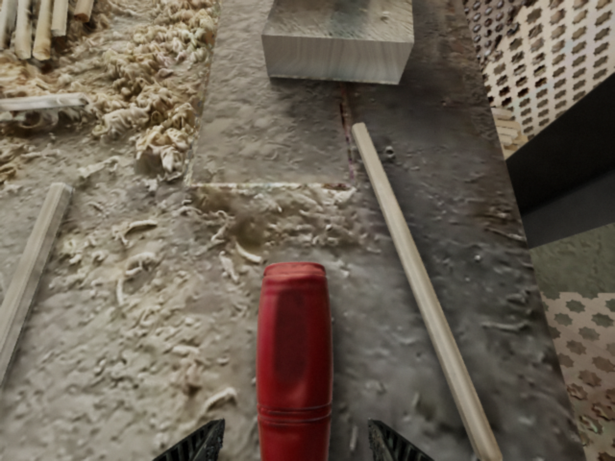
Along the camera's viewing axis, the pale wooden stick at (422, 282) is 0.12 m out.
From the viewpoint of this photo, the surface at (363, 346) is 0.12 m away.
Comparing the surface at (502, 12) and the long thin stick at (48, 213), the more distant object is the surface at (502, 12).
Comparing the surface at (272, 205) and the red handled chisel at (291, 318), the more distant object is the surface at (272, 205).
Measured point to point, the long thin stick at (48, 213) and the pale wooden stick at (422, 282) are 0.24 m apart.
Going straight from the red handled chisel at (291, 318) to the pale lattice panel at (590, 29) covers 1.69 m.
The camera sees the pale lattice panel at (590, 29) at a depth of 0.91 m.
